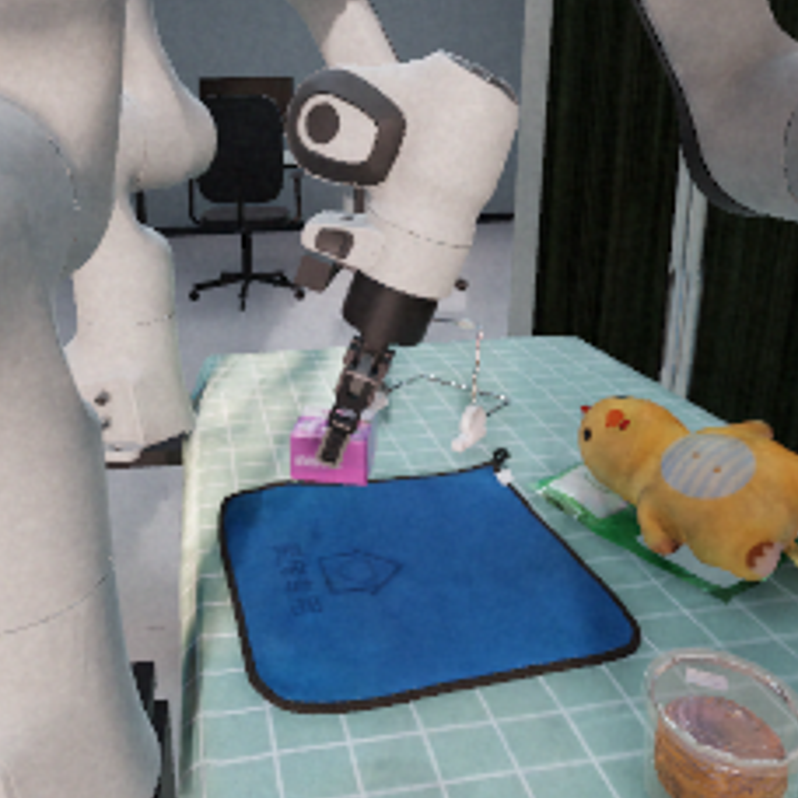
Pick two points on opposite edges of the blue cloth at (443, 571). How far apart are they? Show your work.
Real size ≈ 29.7 cm
Edges: (235, 613), (569, 547)
Apparent size = √((569 − 235)² + (613 − 547)²) = 340 px
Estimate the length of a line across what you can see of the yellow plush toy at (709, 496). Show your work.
Real size ≈ 11.4 cm
Edges: (698, 559), (723, 427)
Apparent size = √((723 − 698)² + (559 − 427)²) = 134 px
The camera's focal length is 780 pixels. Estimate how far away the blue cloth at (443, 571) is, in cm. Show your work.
Depth = focal length × real size / apparent size = 780 × 29.7 / 340 = 68.1 cm
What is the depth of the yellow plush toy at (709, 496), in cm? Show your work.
Depth = focal length × real size / apparent size = 780 × 11.4 / 134 = 66.4 cm
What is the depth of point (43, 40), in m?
0.345
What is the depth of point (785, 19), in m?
1.110
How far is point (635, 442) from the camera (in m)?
0.685
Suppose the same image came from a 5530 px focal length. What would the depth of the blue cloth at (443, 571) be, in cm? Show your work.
Depth = focal length × real size / apparent size = 5530 × 29.7 / 340 = 483.1 cm
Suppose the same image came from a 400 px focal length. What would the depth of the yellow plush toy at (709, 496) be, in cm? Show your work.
Depth = focal length × real size / apparent size = 400 × 11.4 / 134 = 34.0 cm
